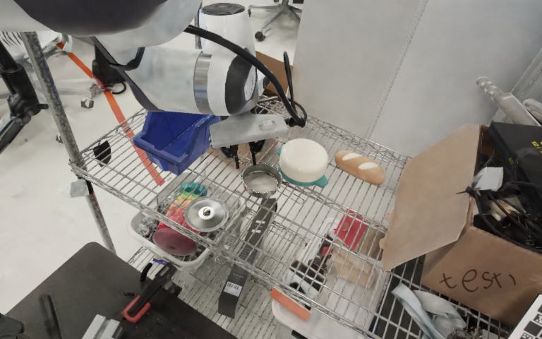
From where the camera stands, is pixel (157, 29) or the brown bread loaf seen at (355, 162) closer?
pixel (157, 29)
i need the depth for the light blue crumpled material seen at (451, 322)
around 704 mm
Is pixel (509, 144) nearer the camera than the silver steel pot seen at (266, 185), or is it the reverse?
pixel (509, 144)
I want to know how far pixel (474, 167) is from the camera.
around 717 mm
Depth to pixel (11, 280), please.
around 1366 mm
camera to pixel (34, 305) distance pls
around 606 mm
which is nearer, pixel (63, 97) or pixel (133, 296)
pixel (133, 296)
